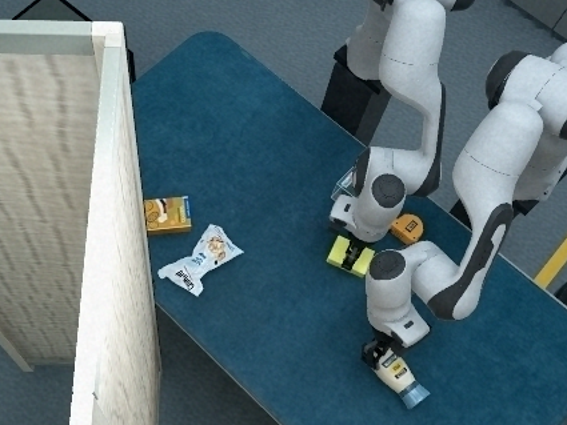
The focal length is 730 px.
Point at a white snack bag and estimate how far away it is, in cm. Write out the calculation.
Location: (215, 249)
Opposite edges: (177, 283), (226, 237)
Size in the image = sqrt((226 - 177)^2 + (283 - 237)^2) = 67 px
Physical size ≈ 17.3 cm
Depth = focal length * physical size / size in the image = 730 * 17.3 / 67 = 188.5 cm
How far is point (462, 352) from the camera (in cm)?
174.9
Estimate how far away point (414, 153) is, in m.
1.570
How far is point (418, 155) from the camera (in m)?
1.565
